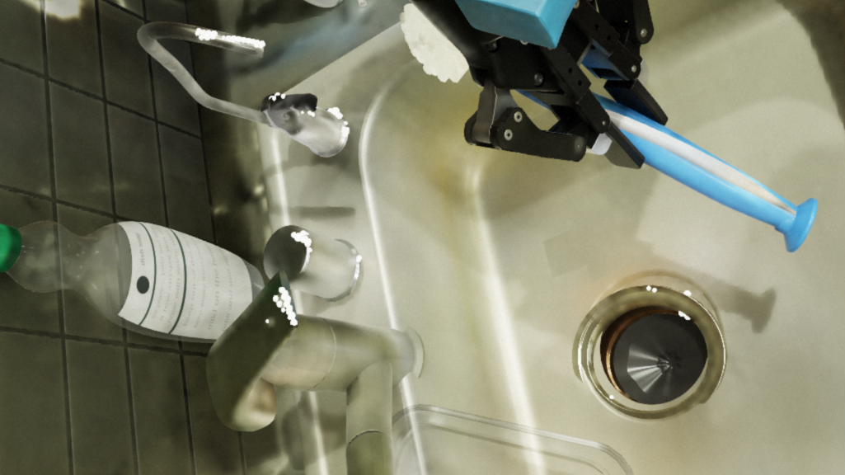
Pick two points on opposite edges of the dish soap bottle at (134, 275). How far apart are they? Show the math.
Actual span ≈ 7.5 cm
Opposite edges: (118, 325), (152, 224)
Apparent span = sqrt((152 - 118)^2 + (325 - 224)^2) = 107 px
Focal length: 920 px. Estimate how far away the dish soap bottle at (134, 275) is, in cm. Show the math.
Distance = focal length * actual span / apparent span = 920 * 7.5 / 107 = 64.5 cm
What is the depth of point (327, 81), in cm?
72.4
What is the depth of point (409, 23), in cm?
51.6
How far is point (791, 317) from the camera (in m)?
0.652
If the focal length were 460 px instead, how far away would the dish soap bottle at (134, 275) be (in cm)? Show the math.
Distance = focal length * actual span / apparent span = 460 * 7.5 / 107 = 32.2 cm
